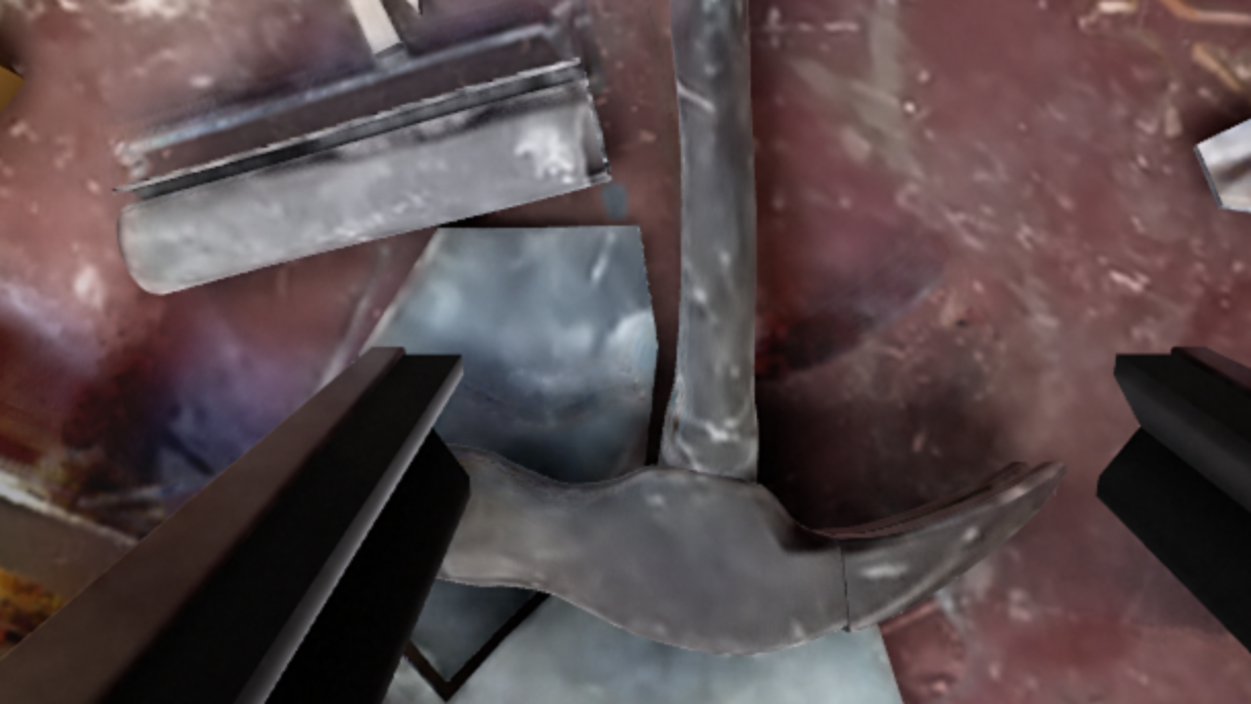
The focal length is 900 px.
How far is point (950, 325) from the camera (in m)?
0.21
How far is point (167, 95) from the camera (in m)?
0.23
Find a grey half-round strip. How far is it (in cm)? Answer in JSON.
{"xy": [314, 185], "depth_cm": 19.9}
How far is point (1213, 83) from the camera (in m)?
0.21
